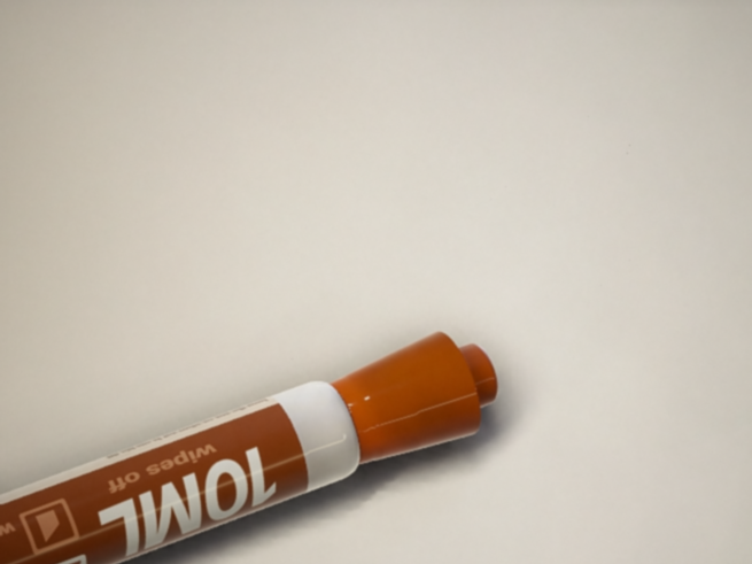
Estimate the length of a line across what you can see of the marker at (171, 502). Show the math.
Physical span ≈ 1.7 cm
Endpoints: (149, 441), (185, 537)
Span in the image = sqrt((185 - 149)^2 + (537 - 441)^2) = 103 px
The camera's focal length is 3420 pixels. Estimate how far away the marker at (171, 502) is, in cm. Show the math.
Distance from the camera = focal length * physical span / span in the image = 3420 * 1.7 / 103 = 56.4 cm
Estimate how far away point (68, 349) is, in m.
0.592
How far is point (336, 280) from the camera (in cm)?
60.6
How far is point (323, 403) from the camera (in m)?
0.575
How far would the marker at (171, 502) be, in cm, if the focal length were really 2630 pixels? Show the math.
Distance from the camera = focal length * physical span / span in the image = 2630 * 1.7 / 103 = 43.4 cm
